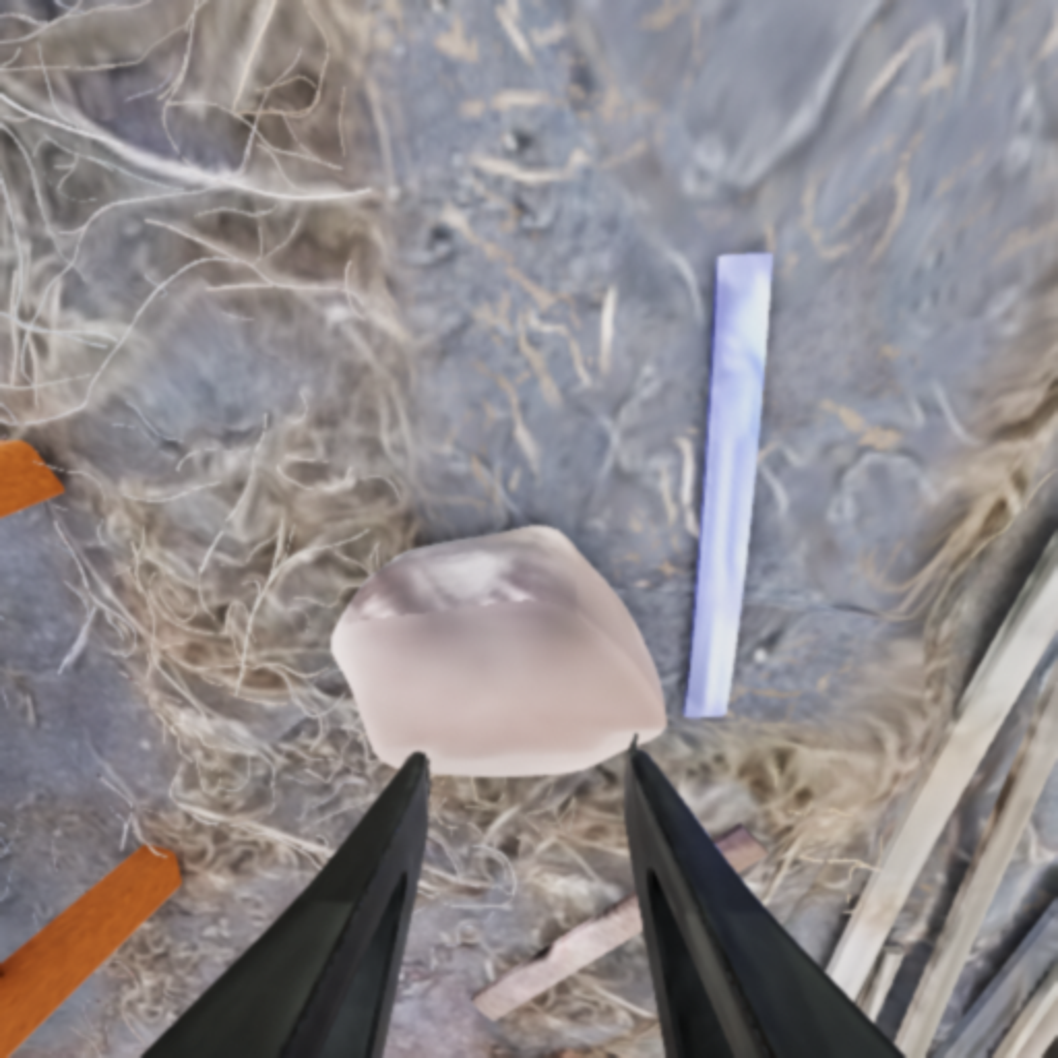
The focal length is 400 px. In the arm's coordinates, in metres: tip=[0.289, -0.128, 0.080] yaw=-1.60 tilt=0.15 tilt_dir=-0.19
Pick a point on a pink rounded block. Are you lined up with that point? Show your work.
Pink rounded block: at (482, 689)
Going straight down, the gripper lands at: (526, 607)
Error right in the image ~ -0.021 m
Error up in the image ~ -0.047 m
Image right, in the arm's axes = (cos(yaw), sin(yaw)) = (cos(-1.60), sin(-1.60)) = (-0.029, -1.000)
Image up, in the arm's axes = (-sin(yaw), cos(yaw)) = (1.000, -0.029)
Move = error right * image right + error up * image up = -0.021 * (-0.029, -1.000) + (-0.047) * (1.000, -0.029) = (-0.046, 0.022) m
Target = tip + move = (0.289, -0.128) + (-0.046, 0.022) = (0.243, -0.106) m
Length of the move = sqrt((-0.046)**2 + 0.022**2) = 0.051 m
Lined up (within 0.02 m)? 0.051 >= 0.02, so no
